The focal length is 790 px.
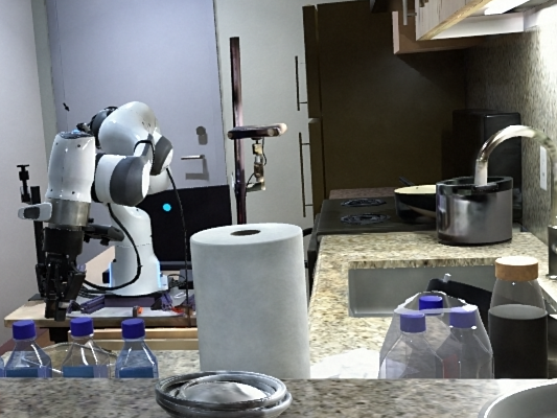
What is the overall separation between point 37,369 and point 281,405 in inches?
15.16

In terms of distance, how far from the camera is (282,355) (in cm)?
100.2

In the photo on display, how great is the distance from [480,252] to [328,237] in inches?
19.52

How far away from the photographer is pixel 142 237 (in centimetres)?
223.9

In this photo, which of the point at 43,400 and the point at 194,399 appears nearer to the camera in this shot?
the point at 194,399

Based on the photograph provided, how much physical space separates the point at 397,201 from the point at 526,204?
0.385m

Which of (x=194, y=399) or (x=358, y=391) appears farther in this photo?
(x=358, y=391)

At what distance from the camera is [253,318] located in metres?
0.983

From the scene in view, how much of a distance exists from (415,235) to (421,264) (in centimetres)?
33.9

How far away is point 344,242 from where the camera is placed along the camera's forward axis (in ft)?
7.936

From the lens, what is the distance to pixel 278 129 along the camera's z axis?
2192 millimetres

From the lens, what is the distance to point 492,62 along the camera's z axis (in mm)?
2914

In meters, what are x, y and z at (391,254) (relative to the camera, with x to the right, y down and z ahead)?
(0.304, 0.124, 2.224)

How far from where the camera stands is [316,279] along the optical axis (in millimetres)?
1990

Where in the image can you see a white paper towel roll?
[233, 295]

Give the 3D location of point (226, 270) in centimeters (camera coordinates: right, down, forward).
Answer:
(-6.5, 7.5, 97.8)

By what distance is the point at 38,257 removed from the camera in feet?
7.954
